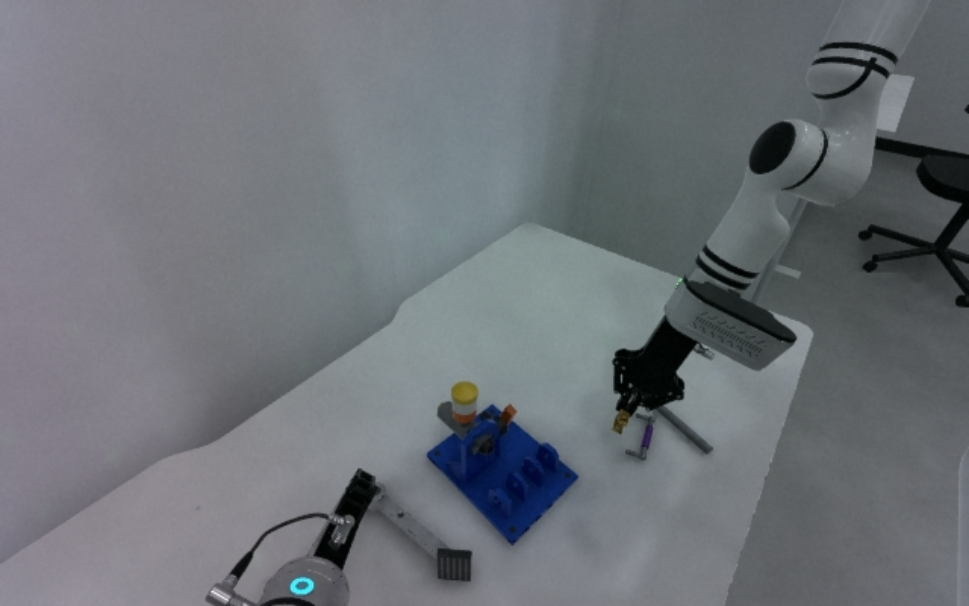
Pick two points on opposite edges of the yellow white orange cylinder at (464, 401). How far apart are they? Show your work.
Real size ~ 4.7 cm
Edge pixels: (464, 381), (464, 422)
Apparent size = 422 - 381 = 41 px
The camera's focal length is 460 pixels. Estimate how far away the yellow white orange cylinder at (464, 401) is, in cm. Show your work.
Depth = focal length * real size / apparent size = 460 * 4.7 / 41 = 52.7 cm
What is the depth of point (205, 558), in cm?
48.2
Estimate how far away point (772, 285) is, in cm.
218.0
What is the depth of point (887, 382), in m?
1.704
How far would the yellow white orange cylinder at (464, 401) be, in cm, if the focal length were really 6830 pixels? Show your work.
Depth = focal length * real size / apparent size = 6830 * 4.7 / 41 = 783.0 cm
